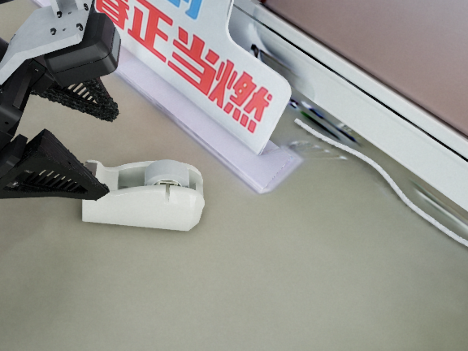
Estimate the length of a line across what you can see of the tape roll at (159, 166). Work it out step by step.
True size ≈ 4.2 cm
Edges: (144, 172), (188, 173)
Size in pixels = √((188 - 144)² + (173 - 172)²) = 44 px
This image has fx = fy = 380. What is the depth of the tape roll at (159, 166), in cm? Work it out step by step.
Depth = focal length · true size / size in pixels = 380 · 4.2 / 44 = 36.3 cm
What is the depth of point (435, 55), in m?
0.34
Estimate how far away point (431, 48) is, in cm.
33.9
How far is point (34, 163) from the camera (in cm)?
23.6
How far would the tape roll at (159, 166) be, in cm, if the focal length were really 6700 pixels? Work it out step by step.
Depth = focal length · true size / size in pixels = 6700 · 4.2 / 44 = 639.5 cm
